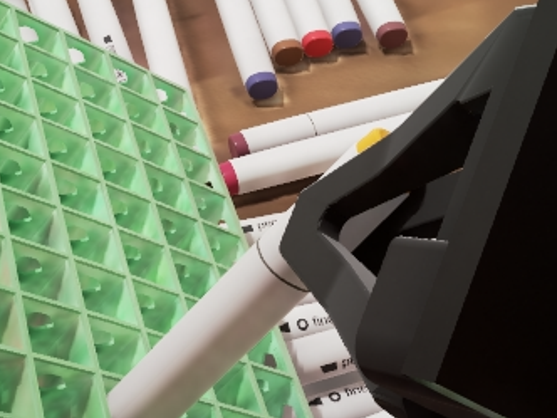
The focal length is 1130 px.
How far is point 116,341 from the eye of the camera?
11.54 inches

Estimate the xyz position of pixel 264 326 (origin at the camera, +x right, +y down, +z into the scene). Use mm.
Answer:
(-3, 26, 247)

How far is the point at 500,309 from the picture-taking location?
130 millimetres

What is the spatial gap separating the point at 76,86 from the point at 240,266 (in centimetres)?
13.8

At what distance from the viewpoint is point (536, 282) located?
5.22 inches

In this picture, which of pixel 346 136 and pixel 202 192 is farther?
pixel 346 136

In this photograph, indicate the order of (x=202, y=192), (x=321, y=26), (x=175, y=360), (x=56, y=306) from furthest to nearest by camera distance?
(x=321, y=26)
(x=202, y=192)
(x=56, y=306)
(x=175, y=360)

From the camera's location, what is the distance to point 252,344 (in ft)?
0.825

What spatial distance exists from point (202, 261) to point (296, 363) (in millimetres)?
70

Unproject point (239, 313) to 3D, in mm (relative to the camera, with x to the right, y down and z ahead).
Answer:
(-9, 23, 244)

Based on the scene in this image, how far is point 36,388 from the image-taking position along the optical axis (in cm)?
24.9

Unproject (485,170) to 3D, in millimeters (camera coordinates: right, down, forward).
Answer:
(24, -4, 133)

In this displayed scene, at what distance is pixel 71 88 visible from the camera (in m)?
0.361

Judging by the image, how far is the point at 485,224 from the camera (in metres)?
0.129

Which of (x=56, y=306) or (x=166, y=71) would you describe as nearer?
(x=56, y=306)

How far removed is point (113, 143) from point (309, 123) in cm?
14.4

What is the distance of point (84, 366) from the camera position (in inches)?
10.48

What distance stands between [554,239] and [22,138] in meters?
0.229

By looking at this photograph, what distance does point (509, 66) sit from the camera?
0.170 metres

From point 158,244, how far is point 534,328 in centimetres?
20.6

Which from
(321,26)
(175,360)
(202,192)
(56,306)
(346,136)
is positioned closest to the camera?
(175,360)
